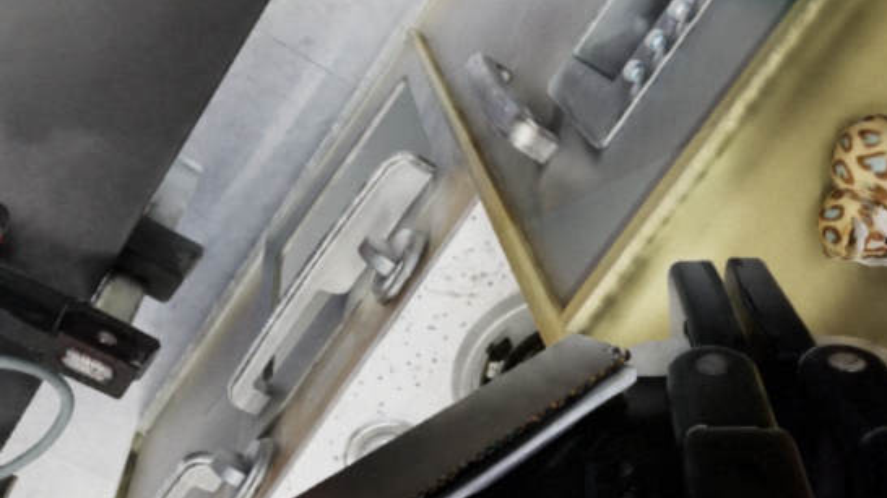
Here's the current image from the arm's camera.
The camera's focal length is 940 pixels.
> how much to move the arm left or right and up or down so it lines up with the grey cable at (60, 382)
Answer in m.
Left 0.215 metres; down 0.110 metres
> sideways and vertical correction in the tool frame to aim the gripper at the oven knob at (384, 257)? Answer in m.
Left 0.127 metres; down 0.154 metres
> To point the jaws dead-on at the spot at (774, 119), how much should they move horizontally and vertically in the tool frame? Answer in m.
Right 0.062 metres; down 0.017 metres
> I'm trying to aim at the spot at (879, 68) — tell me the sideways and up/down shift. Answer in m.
Right 0.104 metres; up 0.002 metres
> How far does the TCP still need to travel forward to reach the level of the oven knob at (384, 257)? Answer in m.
0.397 metres
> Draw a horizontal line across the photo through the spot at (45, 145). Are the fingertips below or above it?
Below
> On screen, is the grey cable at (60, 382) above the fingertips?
No
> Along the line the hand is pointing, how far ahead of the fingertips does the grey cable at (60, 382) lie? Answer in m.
0.162 metres
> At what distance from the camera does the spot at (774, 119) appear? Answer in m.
0.372 metres
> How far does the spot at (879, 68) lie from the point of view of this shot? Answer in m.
0.372 metres
